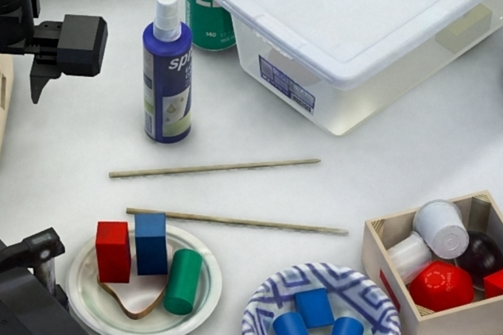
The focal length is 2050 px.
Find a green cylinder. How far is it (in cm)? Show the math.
Pixel: (183, 294)
Edge pixels: (176, 314), (190, 249)
Span in the image = sqrt((190 - 176)**2 + (314 - 249)**2) = 66 px
Real span ~ 6.6 cm
Depth = focal length * real span / span in the image = 2050 * 6.6 / 66 = 205.0 cm
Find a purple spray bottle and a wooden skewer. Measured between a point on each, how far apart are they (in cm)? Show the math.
Purple spray bottle: at (158, 102), depth ~ 211.2 cm
Wooden skewer: at (110, 174), depth ~ 212.2 cm
Offset across the image ~ 9.0 cm
Depth offset = 212.2 - 211.2 = 1.0 cm
Distance = sqrt(offset across the image**2 + depth offset**2) = sqrt(9.0**2 + 1.0**2) = 9.1 cm
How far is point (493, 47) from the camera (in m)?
2.256
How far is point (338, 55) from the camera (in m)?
2.076
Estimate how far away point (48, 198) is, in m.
2.107
